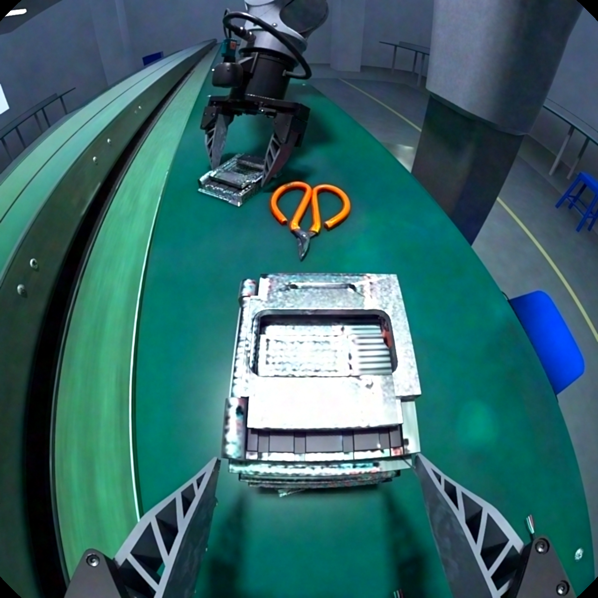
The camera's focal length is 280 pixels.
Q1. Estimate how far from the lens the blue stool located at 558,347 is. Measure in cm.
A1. 51 cm

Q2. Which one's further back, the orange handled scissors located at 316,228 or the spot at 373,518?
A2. the orange handled scissors located at 316,228

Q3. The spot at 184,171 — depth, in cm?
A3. 36 cm

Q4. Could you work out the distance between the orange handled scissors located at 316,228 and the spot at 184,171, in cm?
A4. 24 cm

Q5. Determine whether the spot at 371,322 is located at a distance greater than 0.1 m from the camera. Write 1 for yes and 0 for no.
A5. 1

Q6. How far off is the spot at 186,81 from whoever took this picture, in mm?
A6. 871 mm

